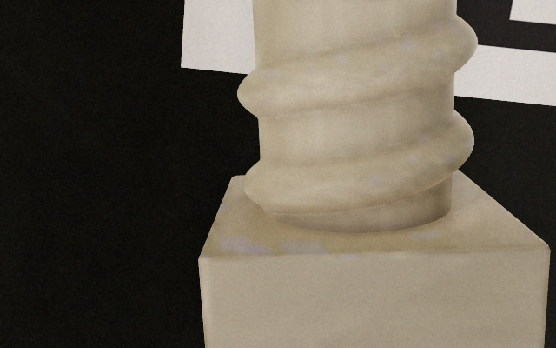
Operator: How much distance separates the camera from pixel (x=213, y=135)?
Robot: 137 millimeters
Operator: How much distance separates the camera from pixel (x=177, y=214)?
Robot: 142 millimeters
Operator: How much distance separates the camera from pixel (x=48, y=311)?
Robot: 149 millimeters
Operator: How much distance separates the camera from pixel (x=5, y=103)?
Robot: 136 millimeters
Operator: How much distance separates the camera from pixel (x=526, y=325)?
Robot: 52 millimeters
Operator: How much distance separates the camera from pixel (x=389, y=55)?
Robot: 50 millimeters
